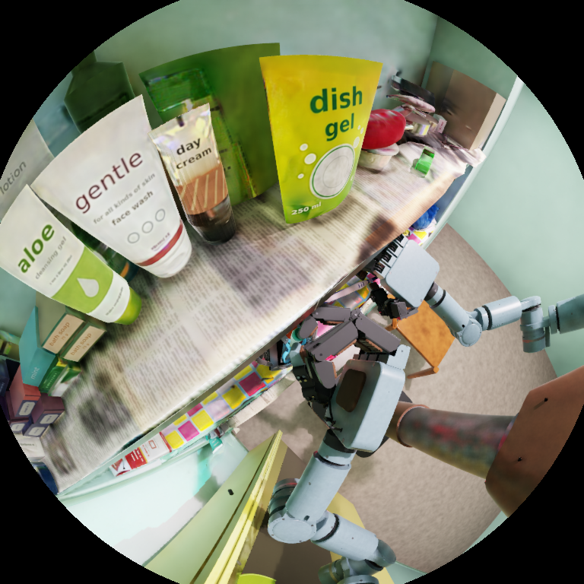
The scene depth at the point at (141, 108) is 6.6 cm.
The z-distance from the camera to the wide white tube at (121, 184) is 8.7 cm.
For the brown cardboard box at (473, 133) versus the point at (293, 434), the deeper object is the point at (293, 434).
